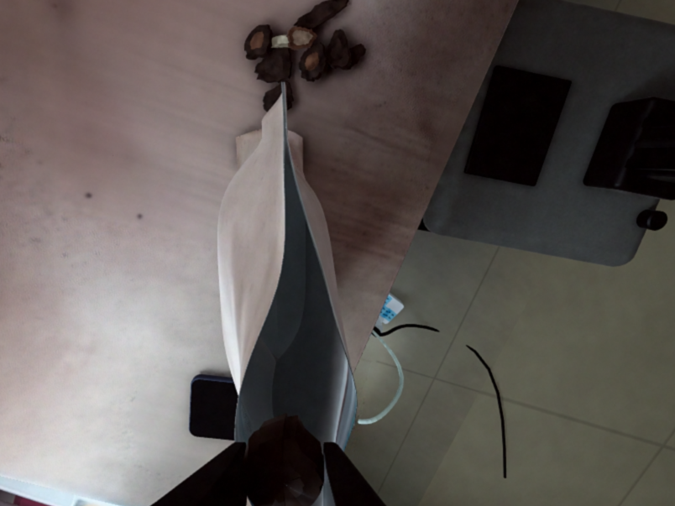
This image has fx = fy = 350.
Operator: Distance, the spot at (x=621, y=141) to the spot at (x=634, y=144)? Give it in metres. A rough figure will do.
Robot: Between the spot at (x=621, y=141) and the spot at (x=634, y=144), the distance is 0.03 metres.
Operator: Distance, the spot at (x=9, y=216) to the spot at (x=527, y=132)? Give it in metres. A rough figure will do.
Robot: Between the spot at (x=9, y=216) and the spot at (x=527, y=132), the distance is 0.80 metres.
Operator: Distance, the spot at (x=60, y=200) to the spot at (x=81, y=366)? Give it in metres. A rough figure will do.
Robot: Between the spot at (x=60, y=200) and the spot at (x=81, y=366), the distance is 0.17 metres.
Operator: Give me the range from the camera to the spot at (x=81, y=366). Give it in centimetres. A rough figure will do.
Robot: The spot at (x=81, y=366) sits 33 centimetres from the camera.
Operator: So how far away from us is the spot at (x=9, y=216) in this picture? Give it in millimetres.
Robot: Seen from the camera, the spot at (x=9, y=216) lies at a depth of 290 millimetres.
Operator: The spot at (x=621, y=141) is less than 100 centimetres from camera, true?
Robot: yes
